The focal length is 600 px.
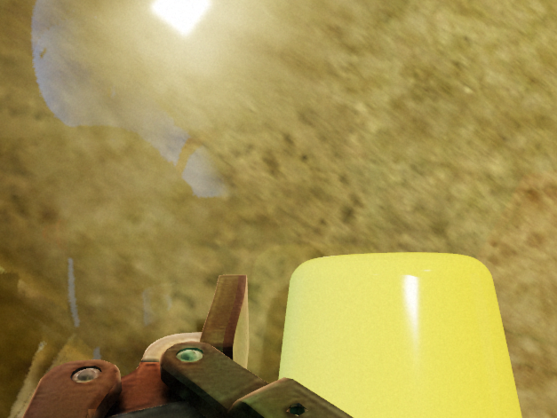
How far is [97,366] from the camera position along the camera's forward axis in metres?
0.109

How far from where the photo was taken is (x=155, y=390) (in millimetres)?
111

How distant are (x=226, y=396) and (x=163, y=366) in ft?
0.054

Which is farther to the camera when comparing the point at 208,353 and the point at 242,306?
the point at 242,306

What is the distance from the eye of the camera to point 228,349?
120 millimetres

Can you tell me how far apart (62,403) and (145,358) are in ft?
0.079

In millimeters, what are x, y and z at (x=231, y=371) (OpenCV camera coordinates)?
(-8, 29, 107)

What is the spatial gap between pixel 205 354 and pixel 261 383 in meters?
0.015

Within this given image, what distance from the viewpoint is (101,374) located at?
10.7 cm

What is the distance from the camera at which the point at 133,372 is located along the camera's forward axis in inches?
4.62

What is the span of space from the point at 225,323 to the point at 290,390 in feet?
0.127

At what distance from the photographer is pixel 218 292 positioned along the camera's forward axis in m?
0.144

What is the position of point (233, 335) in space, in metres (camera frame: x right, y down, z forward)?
(-0.010, 0.027, 0.125)

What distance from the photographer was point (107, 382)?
0.104 meters

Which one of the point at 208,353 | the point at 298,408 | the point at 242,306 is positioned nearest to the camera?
the point at 298,408

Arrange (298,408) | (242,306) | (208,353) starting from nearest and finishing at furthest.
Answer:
(298,408) < (208,353) < (242,306)

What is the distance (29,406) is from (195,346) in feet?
0.102

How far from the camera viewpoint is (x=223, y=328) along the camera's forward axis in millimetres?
128

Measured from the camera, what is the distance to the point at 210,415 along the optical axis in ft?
0.325

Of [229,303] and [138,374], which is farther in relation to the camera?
[229,303]

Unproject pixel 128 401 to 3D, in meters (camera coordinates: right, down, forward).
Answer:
(-0.027, 0.035, 0.108)
